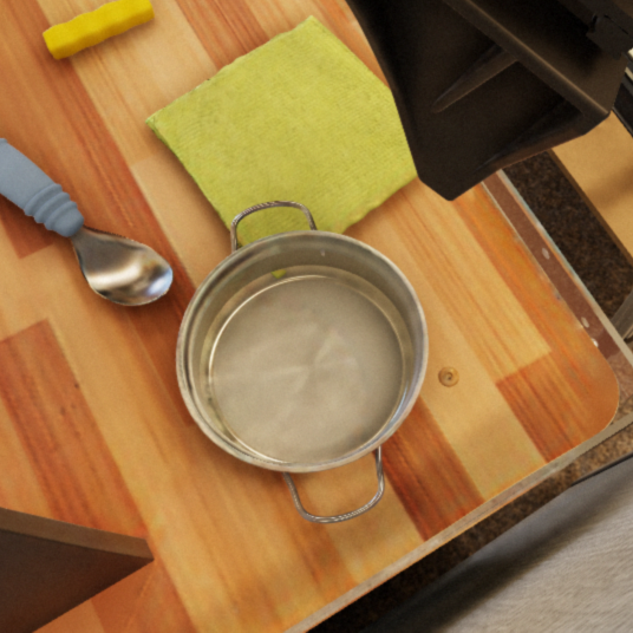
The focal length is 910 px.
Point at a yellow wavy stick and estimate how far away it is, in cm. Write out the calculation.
Position in the image: (125, 8)
Opposite edges: (47, 46), (149, 3)
Span in pixels = sqrt((149 - 47)^2 + (46 - 3)^2) = 111 px
Actual span: about 5.2 cm
Distance = focal length * actual span / span in pixels = 910 * 5.2 / 111 = 42.6 cm
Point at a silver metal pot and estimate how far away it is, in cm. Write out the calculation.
Position in the image: (252, 338)
Opposite edges: (251, 463), (367, 244)
Span in pixels = sqrt((367 - 251)^2 + (463 - 244)^2) = 248 px
Actual span: about 9.8 cm
Distance = focal length * actual span / span in pixels = 910 * 9.8 / 248 = 36.0 cm
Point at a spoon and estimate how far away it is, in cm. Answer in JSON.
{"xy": [117, 255], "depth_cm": 39.6}
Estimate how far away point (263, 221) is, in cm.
39.8
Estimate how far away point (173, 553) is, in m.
0.350
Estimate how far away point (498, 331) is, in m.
0.396
